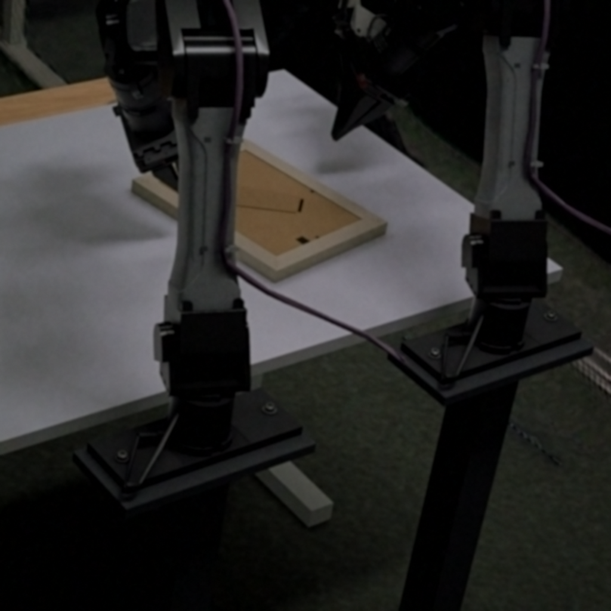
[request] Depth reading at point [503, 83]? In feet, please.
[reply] 6.4 feet
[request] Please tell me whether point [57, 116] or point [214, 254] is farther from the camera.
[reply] point [57, 116]
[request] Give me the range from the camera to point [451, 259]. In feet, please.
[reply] 7.2 feet
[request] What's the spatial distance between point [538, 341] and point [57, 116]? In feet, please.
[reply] 2.4 feet
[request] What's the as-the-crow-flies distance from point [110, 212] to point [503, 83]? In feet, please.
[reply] 1.7 feet
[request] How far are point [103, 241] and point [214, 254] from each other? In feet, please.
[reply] 1.4 feet
